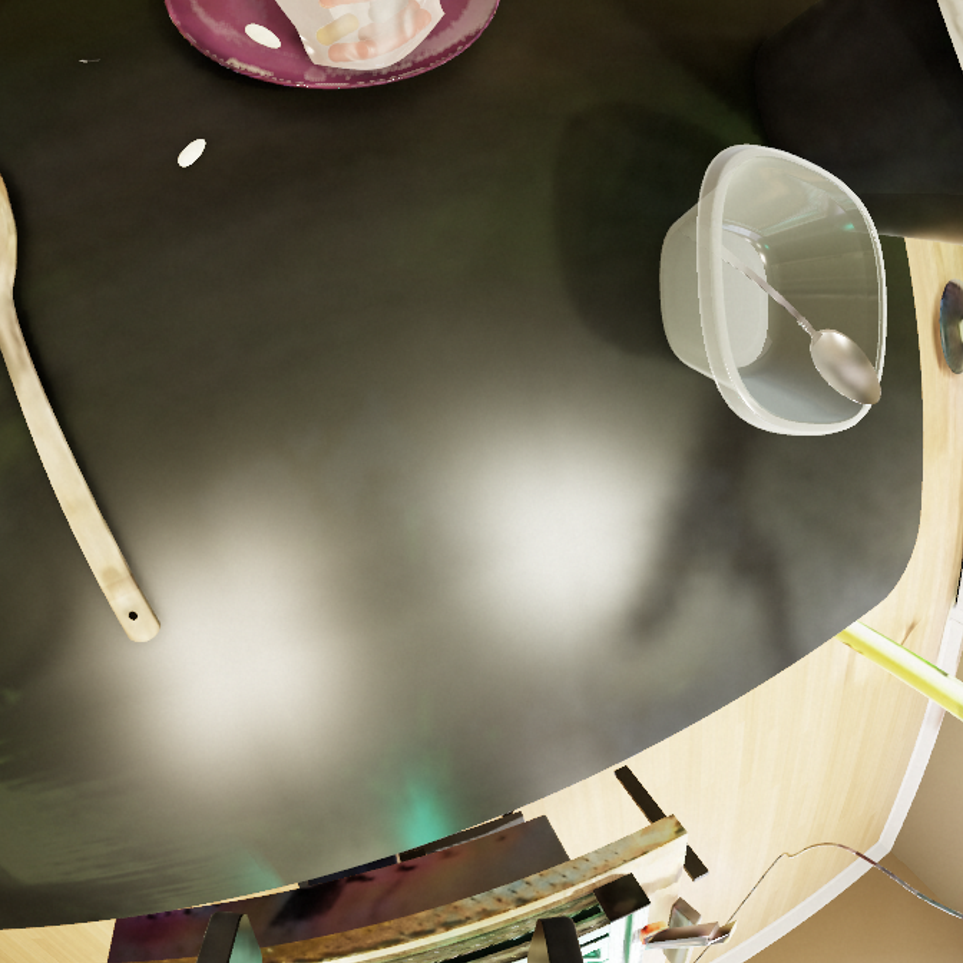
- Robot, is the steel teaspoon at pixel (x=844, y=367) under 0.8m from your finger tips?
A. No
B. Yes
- B
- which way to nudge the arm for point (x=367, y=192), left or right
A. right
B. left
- B
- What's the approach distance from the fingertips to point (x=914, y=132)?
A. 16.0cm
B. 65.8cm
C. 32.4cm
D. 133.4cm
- A
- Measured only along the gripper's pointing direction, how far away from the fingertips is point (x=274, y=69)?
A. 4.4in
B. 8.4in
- B
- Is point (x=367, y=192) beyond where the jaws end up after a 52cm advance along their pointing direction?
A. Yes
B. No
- B
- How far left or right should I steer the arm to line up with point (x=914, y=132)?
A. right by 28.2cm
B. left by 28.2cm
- A
